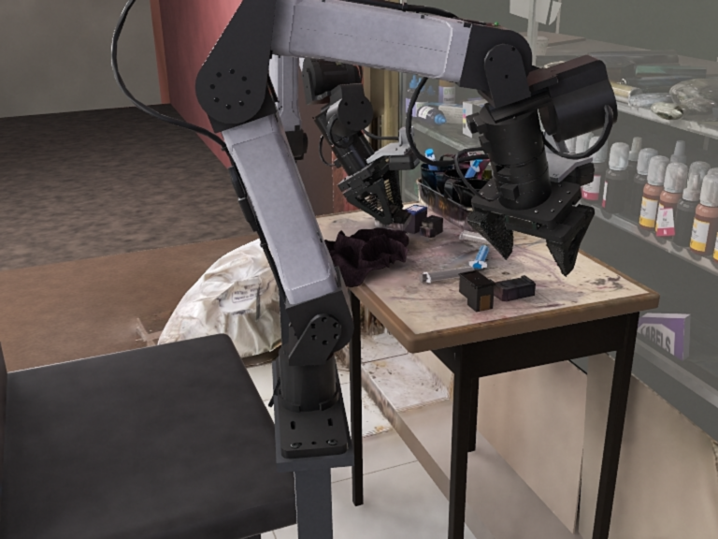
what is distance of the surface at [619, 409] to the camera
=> About 1.27 m
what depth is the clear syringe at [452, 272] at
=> About 1.22 m
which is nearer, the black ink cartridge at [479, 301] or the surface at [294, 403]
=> The surface at [294, 403]
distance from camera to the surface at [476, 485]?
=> About 1.72 m
